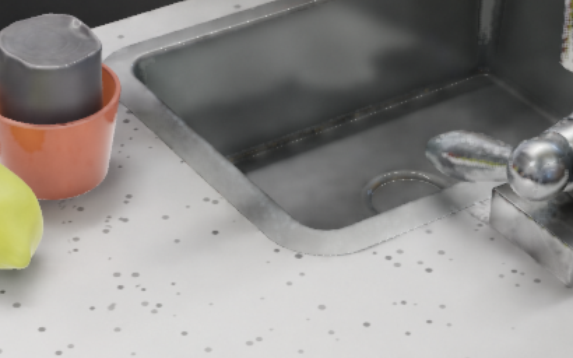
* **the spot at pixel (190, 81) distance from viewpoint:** 0.871 metres
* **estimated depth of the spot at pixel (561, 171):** 0.700 metres
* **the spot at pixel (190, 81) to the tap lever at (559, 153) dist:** 0.229 metres
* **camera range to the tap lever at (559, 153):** 0.702 metres
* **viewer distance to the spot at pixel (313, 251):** 0.733 metres
